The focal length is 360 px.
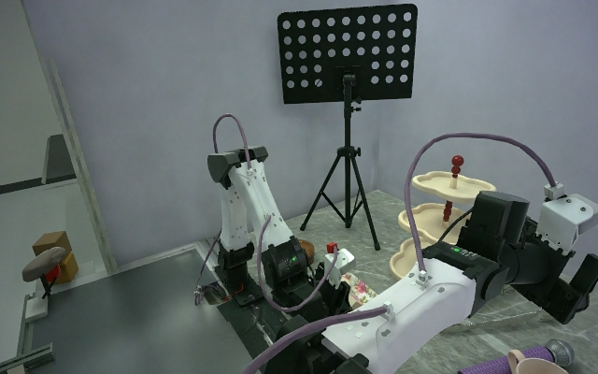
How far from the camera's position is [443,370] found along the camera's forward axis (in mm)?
731

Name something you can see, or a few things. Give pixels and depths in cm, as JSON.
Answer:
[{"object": "black music stand", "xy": [357, 84], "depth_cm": 110.6}]

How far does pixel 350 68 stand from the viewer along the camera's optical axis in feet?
3.57

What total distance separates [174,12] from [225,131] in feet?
1.17

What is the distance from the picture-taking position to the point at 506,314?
0.86 meters

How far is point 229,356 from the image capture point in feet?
2.58

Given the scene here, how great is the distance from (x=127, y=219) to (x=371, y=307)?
0.94 metres

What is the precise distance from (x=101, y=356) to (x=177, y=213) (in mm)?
465

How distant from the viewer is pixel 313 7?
3.814ft

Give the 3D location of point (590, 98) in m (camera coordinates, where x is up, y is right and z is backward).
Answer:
(0.212, 0.700, -0.869)

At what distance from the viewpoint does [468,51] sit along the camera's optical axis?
1101 millimetres

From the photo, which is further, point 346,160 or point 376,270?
point 346,160

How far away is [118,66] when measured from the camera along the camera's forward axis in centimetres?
93.1

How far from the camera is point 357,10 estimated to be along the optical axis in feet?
3.35

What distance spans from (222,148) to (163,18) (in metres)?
0.40

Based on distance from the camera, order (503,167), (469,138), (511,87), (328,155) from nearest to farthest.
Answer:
1. (511,87)
2. (503,167)
3. (469,138)
4. (328,155)

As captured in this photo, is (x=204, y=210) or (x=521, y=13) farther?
(x=204, y=210)

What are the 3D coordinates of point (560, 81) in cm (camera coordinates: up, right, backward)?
(26.6, 66.0, -91.4)
